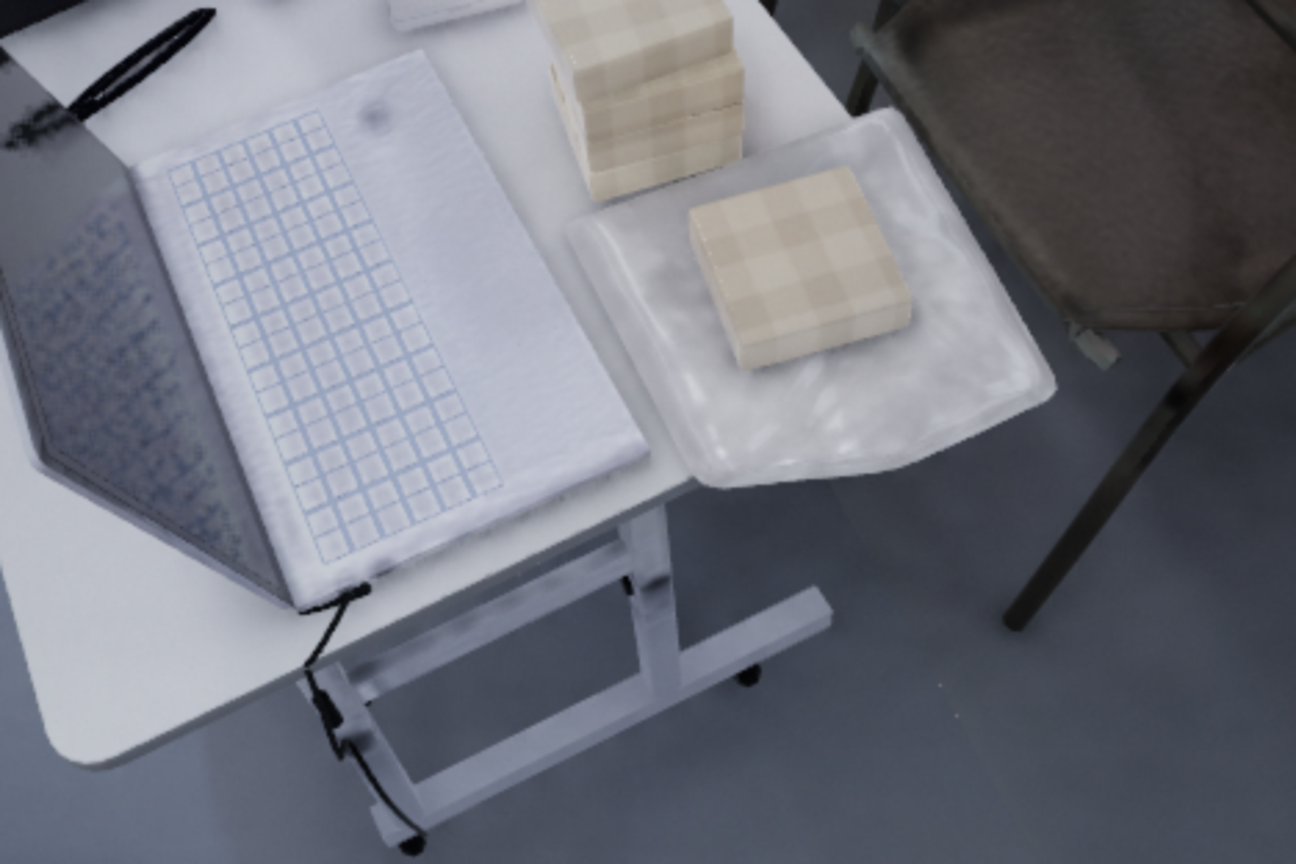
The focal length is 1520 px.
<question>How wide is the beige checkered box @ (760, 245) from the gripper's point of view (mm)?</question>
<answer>103 millimeters</answer>
